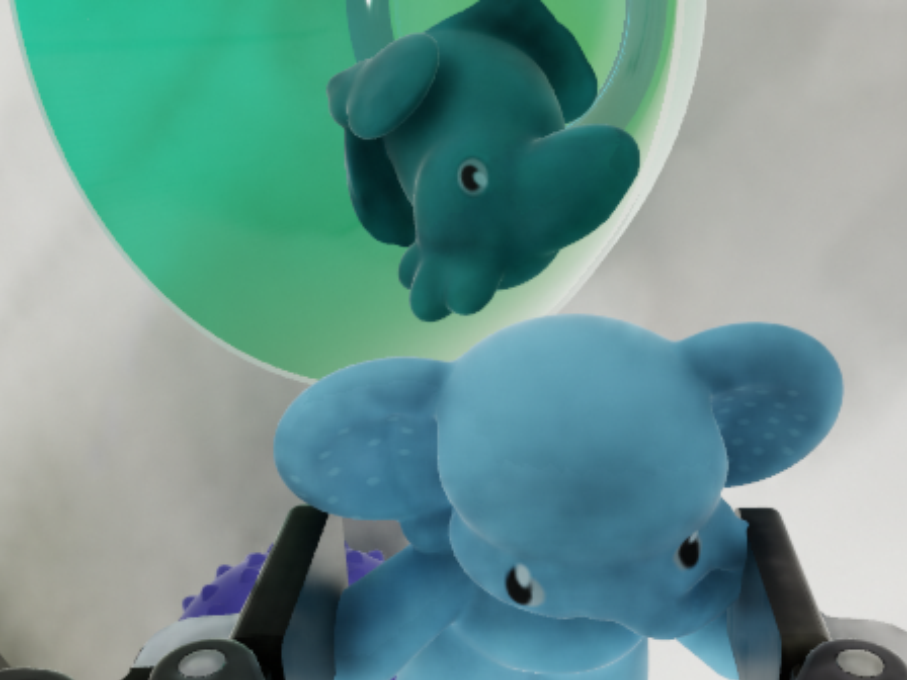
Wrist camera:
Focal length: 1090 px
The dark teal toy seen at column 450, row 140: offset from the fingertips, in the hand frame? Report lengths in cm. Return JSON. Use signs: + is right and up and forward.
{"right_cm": -1.8, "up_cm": 4.8, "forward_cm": 7.9}
